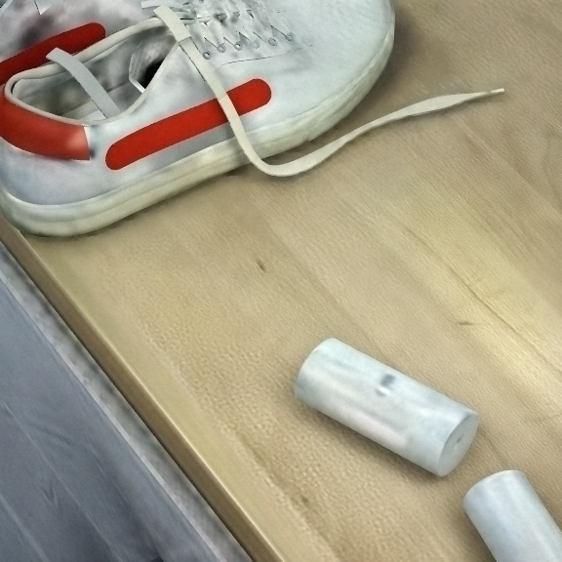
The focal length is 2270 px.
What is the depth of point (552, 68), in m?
1.222
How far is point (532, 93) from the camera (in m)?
1.209
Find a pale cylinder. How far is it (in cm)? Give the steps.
Pixel: (344, 375)
Endpoints: (304, 362), (468, 450)
Size in pixels = √((468 - 304)² + (450 - 362)²) = 186 px
Physical size ≈ 8.5 cm
Distance = focal length · physical size / size in pixels = 2270 · 8.5 / 186 = 103.7 cm
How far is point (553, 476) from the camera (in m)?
1.042
